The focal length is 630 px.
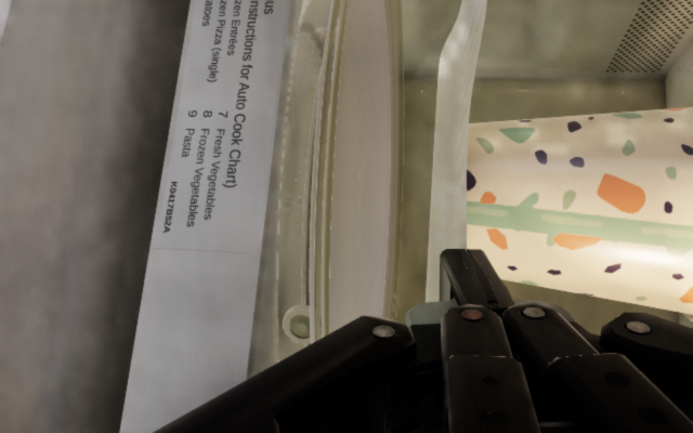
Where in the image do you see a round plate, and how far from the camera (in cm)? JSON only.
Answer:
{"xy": [351, 114], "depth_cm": 24.0}

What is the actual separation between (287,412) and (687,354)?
69 millimetres

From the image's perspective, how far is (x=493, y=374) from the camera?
0.095 m

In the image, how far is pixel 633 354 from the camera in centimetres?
11.3

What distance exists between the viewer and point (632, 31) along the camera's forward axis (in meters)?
0.397

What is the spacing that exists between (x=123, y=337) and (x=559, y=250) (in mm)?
155

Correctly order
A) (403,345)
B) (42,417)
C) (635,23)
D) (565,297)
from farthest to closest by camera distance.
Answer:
(565,297) → (635,23) → (42,417) → (403,345)

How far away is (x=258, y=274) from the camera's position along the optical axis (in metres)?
0.154

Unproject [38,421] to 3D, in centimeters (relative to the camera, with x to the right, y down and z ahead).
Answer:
(-7.1, 4.7, 14.6)

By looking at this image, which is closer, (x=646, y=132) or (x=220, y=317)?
(x=220, y=317)

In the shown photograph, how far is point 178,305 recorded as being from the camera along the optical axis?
0.506ft

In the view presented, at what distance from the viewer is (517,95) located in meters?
0.463

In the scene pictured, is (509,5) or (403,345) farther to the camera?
(509,5)

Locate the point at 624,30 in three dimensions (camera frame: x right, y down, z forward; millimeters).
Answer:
(174, -117, 397)

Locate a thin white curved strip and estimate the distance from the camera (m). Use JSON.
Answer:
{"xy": [455, 138], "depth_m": 0.194}

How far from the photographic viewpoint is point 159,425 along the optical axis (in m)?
0.147

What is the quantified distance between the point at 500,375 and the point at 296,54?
163 millimetres

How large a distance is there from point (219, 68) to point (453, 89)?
79 millimetres

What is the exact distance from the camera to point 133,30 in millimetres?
182
